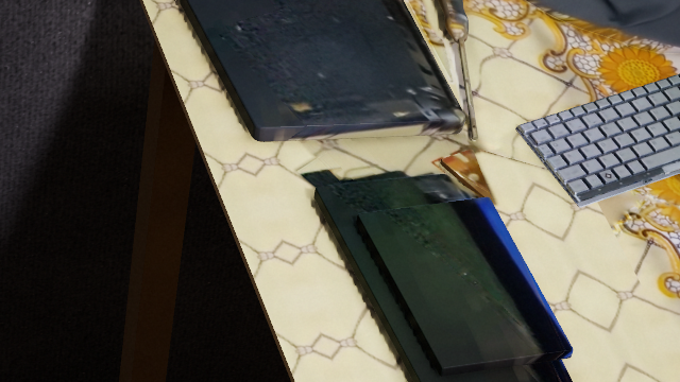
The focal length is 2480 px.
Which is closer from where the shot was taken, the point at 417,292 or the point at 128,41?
the point at 417,292

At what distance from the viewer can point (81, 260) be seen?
2729 millimetres

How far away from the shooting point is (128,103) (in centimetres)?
256.2

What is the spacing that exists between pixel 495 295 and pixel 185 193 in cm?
48.8

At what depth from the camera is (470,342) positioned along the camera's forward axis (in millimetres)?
2091

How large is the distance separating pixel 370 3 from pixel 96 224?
0.47 meters

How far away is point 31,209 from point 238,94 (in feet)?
1.45

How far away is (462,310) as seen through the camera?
2.12 m

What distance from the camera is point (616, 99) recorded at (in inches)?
92.80

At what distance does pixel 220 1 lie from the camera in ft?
7.75

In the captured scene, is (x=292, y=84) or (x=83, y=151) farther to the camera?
(x=83, y=151)

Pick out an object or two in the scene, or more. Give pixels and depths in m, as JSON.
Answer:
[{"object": "grey handled screwdriver", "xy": [453, 7], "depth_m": 2.398}, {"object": "grey laptop keyboard", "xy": [631, 139], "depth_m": 2.321}]

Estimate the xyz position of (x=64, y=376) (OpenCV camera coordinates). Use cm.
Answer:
(-32.0, 21.5, 287.9)

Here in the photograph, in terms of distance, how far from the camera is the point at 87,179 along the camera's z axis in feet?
8.62

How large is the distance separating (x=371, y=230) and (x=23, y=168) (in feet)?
1.80

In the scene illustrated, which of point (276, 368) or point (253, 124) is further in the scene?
point (276, 368)

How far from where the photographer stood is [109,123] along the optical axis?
101.28 inches

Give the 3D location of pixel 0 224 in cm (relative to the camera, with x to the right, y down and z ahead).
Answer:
(-36.1, 3.6, 263.9)
